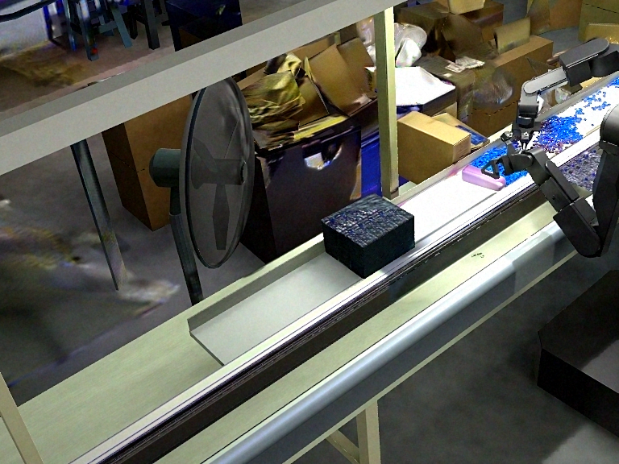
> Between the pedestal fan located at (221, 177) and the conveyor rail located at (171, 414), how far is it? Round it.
Estimated: 0.8 metres.
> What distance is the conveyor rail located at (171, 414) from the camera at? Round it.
2.1 metres from the camera.
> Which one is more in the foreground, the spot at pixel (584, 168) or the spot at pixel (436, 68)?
The spot at pixel (584, 168) is in front.
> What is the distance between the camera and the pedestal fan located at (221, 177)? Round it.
I'd estimate 2.5 metres.
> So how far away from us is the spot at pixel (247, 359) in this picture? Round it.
Maybe 2.2 metres.
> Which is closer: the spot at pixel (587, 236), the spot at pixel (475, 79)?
The spot at pixel (587, 236).
